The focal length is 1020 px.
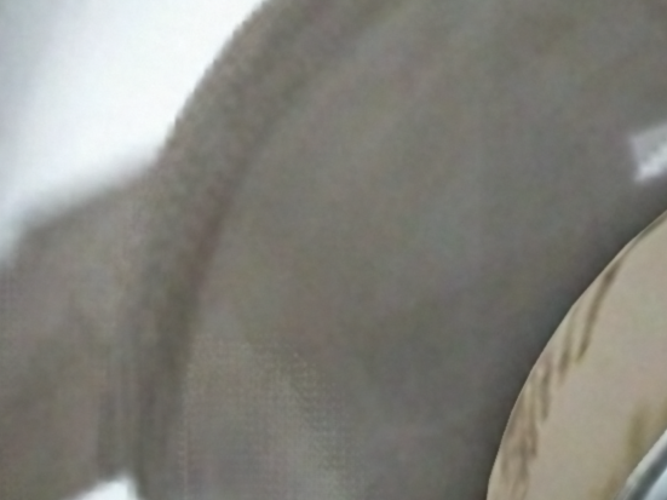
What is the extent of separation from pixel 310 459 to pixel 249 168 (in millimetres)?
38

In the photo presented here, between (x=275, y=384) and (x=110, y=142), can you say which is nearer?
(x=110, y=142)

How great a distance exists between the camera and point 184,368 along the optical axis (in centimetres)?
12.1

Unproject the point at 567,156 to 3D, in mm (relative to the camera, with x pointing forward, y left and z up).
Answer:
(119, -28, 11)

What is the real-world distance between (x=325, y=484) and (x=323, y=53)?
54mm

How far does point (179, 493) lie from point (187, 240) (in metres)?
0.033

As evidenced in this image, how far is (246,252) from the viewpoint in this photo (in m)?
0.117

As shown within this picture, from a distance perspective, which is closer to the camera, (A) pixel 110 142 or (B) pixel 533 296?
(A) pixel 110 142

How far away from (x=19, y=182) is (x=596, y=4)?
0.065 m

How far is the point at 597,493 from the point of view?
0.076 m

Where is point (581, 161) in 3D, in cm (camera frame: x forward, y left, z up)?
(12.0, -3.0, 1.1)

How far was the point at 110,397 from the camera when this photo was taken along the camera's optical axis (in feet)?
0.384

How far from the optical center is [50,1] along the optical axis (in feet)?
0.281

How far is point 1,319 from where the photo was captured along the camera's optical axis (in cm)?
10.0

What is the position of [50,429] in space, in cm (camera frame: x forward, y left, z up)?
(11.1, 3.0, -1.9)

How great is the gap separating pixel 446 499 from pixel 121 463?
0.042 m

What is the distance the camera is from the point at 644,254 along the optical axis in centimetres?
9.3

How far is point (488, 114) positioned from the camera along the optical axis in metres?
0.116

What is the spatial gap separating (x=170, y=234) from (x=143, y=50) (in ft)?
0.080

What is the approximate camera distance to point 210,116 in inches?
4.28
